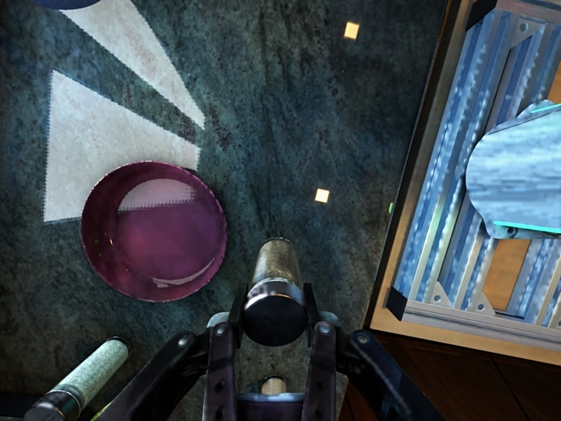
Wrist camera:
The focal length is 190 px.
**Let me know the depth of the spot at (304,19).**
Around 0.238 metres.

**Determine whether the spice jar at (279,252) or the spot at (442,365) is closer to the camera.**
The spice jar at (279,252).

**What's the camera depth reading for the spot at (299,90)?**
Around 0.248 metres.

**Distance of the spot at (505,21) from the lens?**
Around 0.257 metres.

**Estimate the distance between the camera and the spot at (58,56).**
Around 0.236 metres.

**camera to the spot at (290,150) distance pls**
Around 0.256 metres.

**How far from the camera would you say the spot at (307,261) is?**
Around 0.275 metres.

